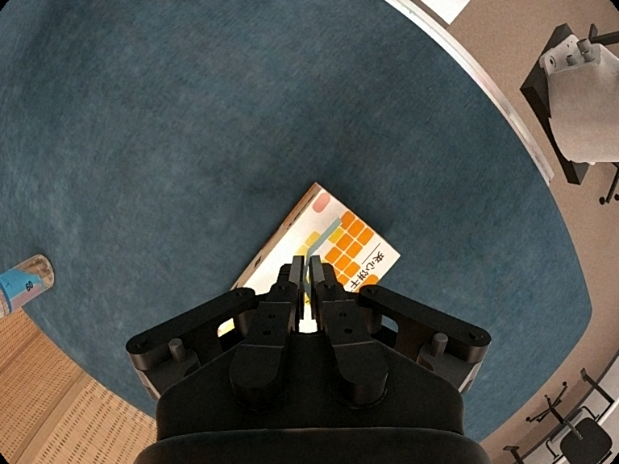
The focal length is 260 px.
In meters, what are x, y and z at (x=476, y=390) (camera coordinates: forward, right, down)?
(0.345, 0.302, 0.286)

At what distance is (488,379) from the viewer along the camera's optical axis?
33.9 centimetres

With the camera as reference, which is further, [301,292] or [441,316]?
[301,292]

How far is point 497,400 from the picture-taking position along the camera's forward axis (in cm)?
36.7

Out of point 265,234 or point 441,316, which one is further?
point 265,234

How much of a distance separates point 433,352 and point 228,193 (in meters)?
0.217

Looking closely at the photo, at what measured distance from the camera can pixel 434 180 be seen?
0.245 meters

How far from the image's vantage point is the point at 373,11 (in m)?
0.196

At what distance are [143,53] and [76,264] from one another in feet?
0.900

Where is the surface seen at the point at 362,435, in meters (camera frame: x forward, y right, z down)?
(0.024, 0.006, 0.024)

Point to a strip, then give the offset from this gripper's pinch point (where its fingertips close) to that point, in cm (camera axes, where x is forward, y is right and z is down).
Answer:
[328, 231], offset (-0.8, 1.2, -2.5)

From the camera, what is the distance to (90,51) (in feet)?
0.595

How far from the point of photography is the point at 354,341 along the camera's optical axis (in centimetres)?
6.9

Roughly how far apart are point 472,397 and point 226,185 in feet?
1.737

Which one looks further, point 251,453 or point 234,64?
point 234,64

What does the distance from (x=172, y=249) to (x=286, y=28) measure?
0.252 metres

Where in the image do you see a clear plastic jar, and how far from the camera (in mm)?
(19,293), 178 mm

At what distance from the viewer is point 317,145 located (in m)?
0.232

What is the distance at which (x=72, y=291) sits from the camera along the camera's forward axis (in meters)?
0.258
